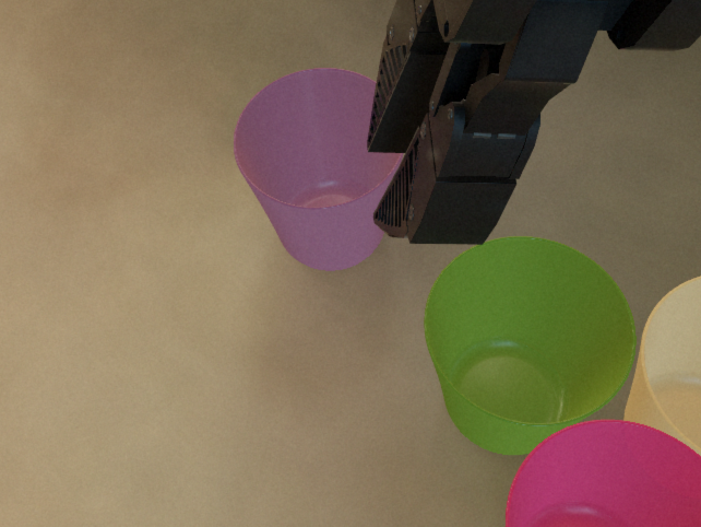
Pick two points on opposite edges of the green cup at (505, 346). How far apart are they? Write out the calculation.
True size ≈ 8.1 cm
Edge pixels: (441, 386), (613, 280)
Size in pixels = sqrt((613 - 441)^2 + (386 - 280)^2) = 202 px
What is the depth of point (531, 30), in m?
0.190
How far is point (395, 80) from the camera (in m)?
0.293
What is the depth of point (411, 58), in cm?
27.7
